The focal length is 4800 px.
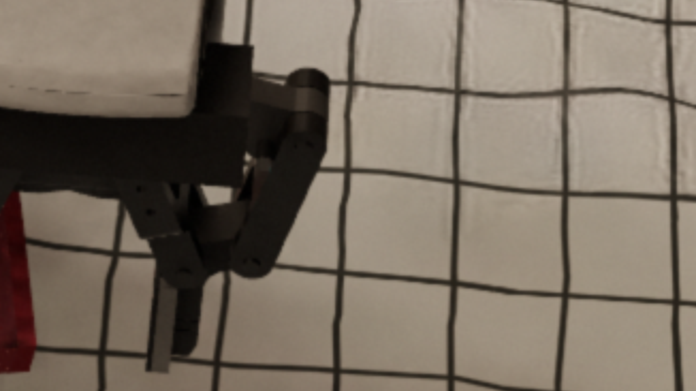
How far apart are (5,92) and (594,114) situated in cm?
55.6

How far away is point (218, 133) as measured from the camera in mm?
1170

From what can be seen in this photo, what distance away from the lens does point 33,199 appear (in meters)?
1.630

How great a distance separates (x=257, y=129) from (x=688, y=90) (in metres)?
0.446

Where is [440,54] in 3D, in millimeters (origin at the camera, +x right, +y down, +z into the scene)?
(33, -50, 1702)

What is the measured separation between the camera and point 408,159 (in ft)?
5.446

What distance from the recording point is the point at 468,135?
167.3 cm

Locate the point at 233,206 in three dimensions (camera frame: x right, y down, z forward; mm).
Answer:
(-31, 3, 1308)

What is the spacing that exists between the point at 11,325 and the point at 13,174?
0.161 metres

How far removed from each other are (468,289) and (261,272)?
325 millimetres

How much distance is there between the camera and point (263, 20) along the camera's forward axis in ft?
5.606

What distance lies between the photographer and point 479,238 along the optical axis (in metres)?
1.636

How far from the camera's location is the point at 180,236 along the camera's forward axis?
4.238ft

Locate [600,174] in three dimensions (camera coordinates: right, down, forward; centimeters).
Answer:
(8.7, -0.7, 166.1)

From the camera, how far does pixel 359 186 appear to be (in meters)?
1.648

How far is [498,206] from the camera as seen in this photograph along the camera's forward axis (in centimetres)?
164.9
